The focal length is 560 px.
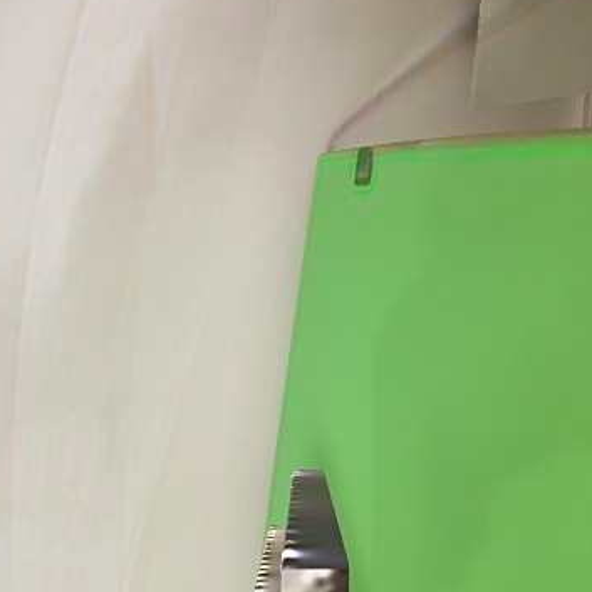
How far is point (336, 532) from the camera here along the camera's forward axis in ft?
0.25

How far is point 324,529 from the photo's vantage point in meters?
0.08

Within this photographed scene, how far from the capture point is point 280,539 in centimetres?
11.1

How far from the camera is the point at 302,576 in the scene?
60 millimetres

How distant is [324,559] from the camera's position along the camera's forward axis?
63mm

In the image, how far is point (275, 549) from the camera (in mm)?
104

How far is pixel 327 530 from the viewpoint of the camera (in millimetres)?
77

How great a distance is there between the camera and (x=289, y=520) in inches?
3.34
